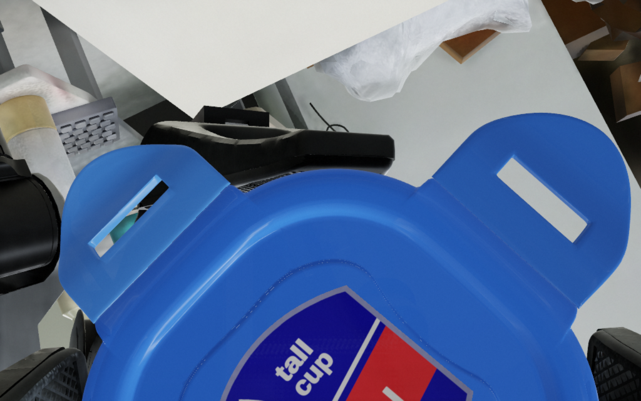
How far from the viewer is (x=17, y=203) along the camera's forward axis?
403 millimetres

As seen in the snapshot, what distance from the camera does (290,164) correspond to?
0.124m

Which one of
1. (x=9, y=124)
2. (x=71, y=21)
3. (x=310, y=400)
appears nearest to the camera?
(x=310, y=400)

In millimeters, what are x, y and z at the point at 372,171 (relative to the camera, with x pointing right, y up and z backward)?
(10, 6, -131)

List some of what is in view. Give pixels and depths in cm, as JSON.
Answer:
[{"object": "blue lid", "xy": [441, 251], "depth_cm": 11.4}]

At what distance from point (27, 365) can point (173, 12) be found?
0.559 meters

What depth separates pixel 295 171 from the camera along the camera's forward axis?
0.421ft

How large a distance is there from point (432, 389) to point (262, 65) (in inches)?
29.71

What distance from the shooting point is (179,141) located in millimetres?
166

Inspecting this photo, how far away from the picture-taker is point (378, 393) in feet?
0.369

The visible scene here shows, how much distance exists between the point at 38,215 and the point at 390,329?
349mm

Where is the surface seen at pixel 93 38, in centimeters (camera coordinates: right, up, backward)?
(-20.4, 14.6, -60.4)

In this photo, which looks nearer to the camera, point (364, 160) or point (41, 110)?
point (364, 160)

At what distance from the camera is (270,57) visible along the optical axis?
823 mm

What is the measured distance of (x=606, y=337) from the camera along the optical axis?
0.364ft

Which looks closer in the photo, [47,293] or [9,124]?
[47,293]

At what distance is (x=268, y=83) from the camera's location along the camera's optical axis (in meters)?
0.903

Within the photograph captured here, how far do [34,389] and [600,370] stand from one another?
0.294ft
